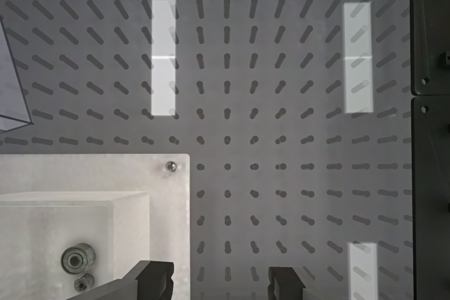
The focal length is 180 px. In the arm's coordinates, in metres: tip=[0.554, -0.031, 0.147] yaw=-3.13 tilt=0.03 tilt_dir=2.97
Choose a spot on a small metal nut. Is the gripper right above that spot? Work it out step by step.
Small metal nut: pixel (85, 278)
Where the gripper would land: (221, 226)
Gap right in the picture ~ -0.113 m
Gap up in the picture ~ -0.044 m
Picture right, in the arm's axes = (cos(yaw), sin(yaw)) = (cos(-3.13), sin(-3.13)) = (-1.000, -0.012)
Picture up, in the arm's axes = (-sin(yaw), cos(yaw)) = (0.012, -1.000)
Move = gap right * picture right + gap up * picture up = -0.113 * (-1.000, -0.012) + (-0.044) * (0.012, -1.000) = (0.112, 0.045) m
Goal = tip + move = (0.554, -0.031) + (0.112, 0.045) = (0.666, 0.014) m
Length of the move = sqrt(0.112**2 + 0.045**2) = 0.121 m
Lined up (within 0.02 m)? 0.121 >= 0.02, so no
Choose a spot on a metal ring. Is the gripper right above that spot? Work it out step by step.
Metal ring: pixel (71, 255)
Where the gripper would land: (221, 226)
Gap right in the picture ~ -0.123 m
Gap up in the picture ~ -0.025 m
Picture right, in the arm's axes = (cos(yaw), sin(yaw)) = (cos(-3.13), sin(-3.13)) = (-1.000, -0.012)
Picture up, in the arm's axes = (-sin(yaw), cos(yaw)) = (0.012, -1.000)
Move = gap right * picture right + gap up * picture up = -0.123 * (-1.000, -0.012) + (-0.025) * (0.012, -1.000) = (0.123, 0.026) m
Goal = tip + move = (0.554, -0.031) + (0.123, 0.026) = (0.677, -0.005) m
Length of the move = sqrt(0.123**2 + 0.026**2) = 0.126 m
Lined up (within 0.02 m)? 0.126 >= 0.02, so no
